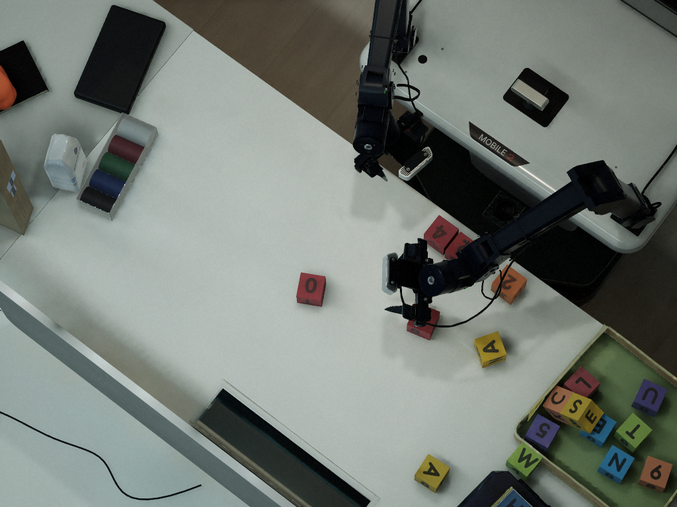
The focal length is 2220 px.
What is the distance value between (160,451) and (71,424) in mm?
182

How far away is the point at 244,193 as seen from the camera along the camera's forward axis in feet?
14.59

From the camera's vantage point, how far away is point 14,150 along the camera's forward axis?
4.48 metres

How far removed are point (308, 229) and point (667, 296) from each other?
1.10 metres

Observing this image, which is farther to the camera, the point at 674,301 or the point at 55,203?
the point at 674,301

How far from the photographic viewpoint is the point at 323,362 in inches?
171.03

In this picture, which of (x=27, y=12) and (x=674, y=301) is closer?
(x=27, y=12)

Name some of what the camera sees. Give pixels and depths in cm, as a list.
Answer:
- green block (631, 431): 424.2 cm
- orange block (560, 401): 425.3 cm
- red letter block (307, 288): 433.5 cm
- black slab (114, 50): 451.4 cm

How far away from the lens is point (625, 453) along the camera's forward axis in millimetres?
4230

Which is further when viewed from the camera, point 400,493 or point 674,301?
point 674,301

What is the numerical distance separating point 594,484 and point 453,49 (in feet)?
3.06

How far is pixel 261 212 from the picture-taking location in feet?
14.55

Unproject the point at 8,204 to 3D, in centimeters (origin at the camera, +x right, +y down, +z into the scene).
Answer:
(-63.0, -9.4, 424.0)

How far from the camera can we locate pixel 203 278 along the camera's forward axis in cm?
439.7

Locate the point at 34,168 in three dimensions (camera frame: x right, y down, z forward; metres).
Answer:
(-0.611, -0.171, 4.470)

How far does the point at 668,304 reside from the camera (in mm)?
5134

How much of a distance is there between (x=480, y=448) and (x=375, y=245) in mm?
457

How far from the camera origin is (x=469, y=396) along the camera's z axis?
4319 mm
